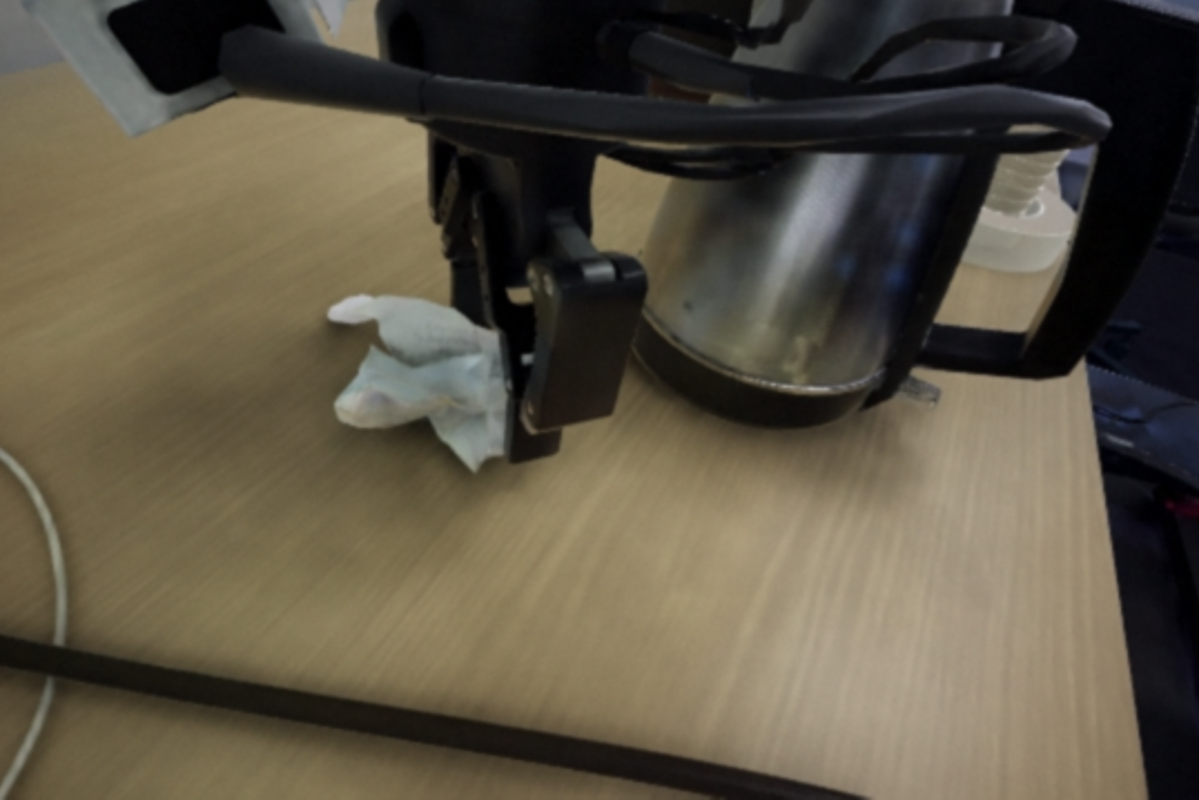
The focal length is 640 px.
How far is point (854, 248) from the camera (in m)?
0.247
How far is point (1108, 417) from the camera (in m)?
0.518
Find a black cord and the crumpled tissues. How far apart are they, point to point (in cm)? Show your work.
Black cord: pixel (139, 671), depth ≈ 18.6 cm
Crumpled tissues: pixel (457, 364), depth ≈ 25.5 cm
Gap in the image plane ≈ 12.4 cm
Depth gap = 25.5 − 18.6 = 6.9 cm
Distance = √(gap in the image plane² + depth gap²) = √(12.4² + 6.9²) = 14.2 cm
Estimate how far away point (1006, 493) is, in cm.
30.3
